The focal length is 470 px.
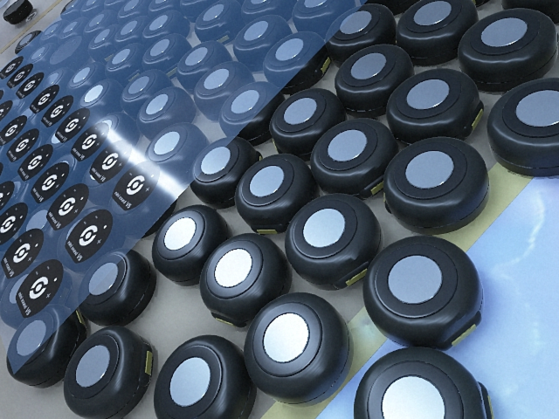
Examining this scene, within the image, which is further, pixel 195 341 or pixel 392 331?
pixel 195 341

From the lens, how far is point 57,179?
225 mm

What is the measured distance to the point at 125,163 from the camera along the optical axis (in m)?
0.20

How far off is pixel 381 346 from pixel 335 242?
0.03 meters

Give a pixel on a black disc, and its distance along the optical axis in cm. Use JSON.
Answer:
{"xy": [23, 73], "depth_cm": 32.7}

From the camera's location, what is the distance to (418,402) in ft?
0.33

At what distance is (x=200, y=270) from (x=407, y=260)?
7.2 cm

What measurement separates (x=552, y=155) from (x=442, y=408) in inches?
2.82

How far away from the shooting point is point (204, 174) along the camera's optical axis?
7.11 inches

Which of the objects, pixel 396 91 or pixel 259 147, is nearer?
pixel 396 91

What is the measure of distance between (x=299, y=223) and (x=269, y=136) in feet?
0.19

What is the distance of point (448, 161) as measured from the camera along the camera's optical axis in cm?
13.3

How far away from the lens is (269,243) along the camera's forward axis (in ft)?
0.49

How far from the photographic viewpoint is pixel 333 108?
17.0 cm

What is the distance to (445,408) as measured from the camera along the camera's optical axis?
0.10 m

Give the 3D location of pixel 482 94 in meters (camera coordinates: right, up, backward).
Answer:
(0.068, 0.039, -0.158)

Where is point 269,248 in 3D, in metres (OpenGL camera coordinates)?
(-0.003, -0.012, -0.146)

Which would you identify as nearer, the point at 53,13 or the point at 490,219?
the point at 490,219
